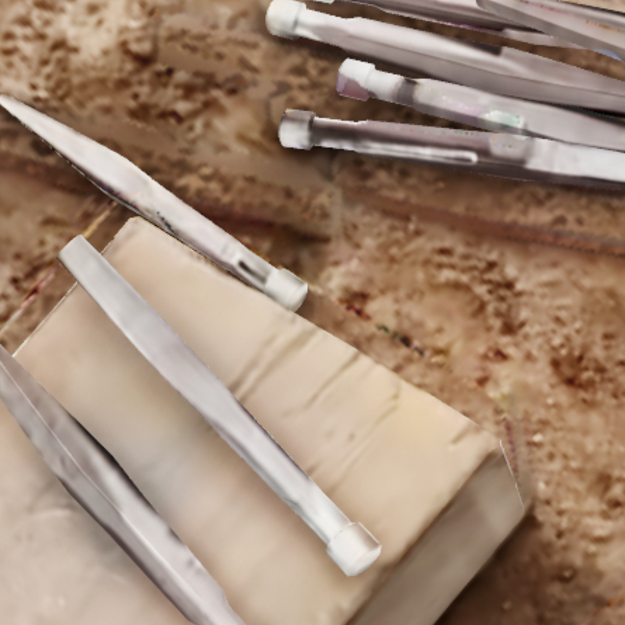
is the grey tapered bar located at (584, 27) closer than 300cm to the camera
Yes

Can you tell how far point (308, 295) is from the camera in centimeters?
About 115.6cm

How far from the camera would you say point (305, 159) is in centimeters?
About 117.8cm

